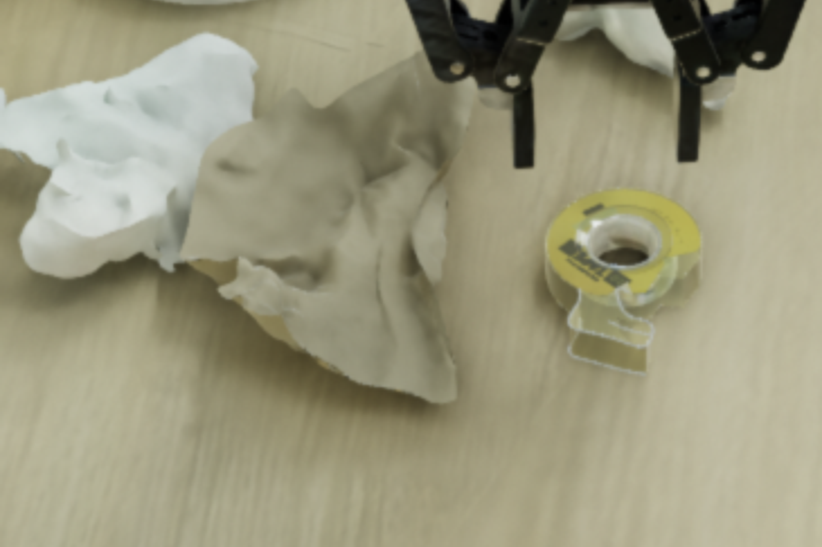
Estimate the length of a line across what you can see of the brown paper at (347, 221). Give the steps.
Actual size ≈ 9.1 cm
Opposite edges: (191, 212), (445, 227)
Size in the image = sqrt((445 - 191)^2 + (227 - 212)^2) = 254 px
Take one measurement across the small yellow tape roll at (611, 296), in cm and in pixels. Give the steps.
Actual size ≈ 5.4 cm
Opposite edges: (547, 281), (700, 281)
Size in the image = 700 - 547 = 153 px
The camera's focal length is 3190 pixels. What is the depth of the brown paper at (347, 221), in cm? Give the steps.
Depth = focal length * actual size / size in the image = 3190 * 9.1 / 254 = 114.3 cm
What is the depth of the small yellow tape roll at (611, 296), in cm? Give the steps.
Depth = focal length * actual size / size in the image = 3190 * 5.4 / 153 = 112.6 cm
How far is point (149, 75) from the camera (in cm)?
119.3
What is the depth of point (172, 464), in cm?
108.7
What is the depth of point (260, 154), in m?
1.147
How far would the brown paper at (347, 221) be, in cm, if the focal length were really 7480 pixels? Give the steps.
Depth = focal length * actual size / size in the image = 7480 * 9.1 / 254 = 268.0 cm
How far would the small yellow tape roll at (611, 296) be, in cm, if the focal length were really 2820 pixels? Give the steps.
Depth = focal length * actual size / size in the image = 2820 * 5.4 / 153 = 99.5 cm
